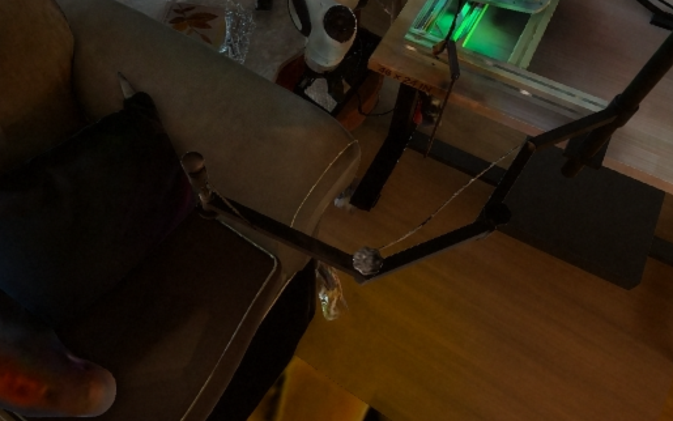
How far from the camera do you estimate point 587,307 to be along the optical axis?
5.383 ft

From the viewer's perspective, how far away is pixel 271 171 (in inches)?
40.64

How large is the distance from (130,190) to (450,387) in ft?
3.44

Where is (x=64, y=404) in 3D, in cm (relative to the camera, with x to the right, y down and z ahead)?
(-51.1, 36.4, 93.5)

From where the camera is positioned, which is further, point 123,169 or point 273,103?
point 273,103

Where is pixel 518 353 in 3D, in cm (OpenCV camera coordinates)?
(53.6, 42.6, 156.1)

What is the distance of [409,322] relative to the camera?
1583 millimetres

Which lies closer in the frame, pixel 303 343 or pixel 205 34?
pixel 205 34

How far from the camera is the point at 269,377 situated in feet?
4.69

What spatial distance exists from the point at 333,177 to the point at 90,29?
25.11 inches

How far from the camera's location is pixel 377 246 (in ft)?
5.55

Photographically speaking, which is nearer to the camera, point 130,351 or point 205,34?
point 130,351

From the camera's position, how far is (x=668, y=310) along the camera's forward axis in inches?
65.11

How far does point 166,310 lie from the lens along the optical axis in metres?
1.14

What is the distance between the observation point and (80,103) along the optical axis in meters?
1.18

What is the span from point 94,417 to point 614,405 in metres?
1.38

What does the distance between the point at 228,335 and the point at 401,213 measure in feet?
2.69
